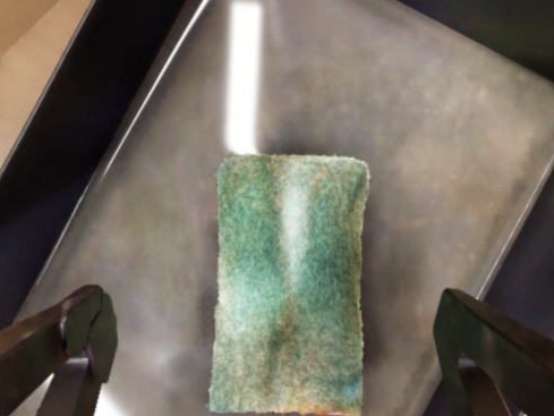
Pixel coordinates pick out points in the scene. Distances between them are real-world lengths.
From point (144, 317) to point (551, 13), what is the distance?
0.193m

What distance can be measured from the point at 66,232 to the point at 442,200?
0.159 m

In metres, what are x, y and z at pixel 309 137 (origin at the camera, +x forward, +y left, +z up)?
(0.165, -0.014, 0.029)

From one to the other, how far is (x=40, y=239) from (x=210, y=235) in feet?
0.217

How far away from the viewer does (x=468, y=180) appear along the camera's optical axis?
0.163 metres

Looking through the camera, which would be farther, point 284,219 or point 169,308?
point 169,308

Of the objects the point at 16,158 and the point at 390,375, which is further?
the point at 390,375

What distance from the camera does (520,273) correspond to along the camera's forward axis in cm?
14.7

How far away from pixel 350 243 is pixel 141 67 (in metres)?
0.110

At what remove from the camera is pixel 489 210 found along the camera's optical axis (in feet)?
0.531

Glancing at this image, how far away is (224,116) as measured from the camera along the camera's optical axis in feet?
0.545

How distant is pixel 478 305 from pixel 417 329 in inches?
3.50

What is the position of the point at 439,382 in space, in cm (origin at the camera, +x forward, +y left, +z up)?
(15.5, -6.7, -7.2)

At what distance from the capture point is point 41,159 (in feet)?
0.446

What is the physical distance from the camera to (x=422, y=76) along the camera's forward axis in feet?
0.545

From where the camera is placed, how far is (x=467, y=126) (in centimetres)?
16.4

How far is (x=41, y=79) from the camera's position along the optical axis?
0.174 m

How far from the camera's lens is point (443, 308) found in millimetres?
88

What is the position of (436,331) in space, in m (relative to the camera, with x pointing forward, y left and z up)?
(0.091, -0.039, -0.030)

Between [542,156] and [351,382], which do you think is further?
[542,156]

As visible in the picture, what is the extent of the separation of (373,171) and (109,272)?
0.120 meters
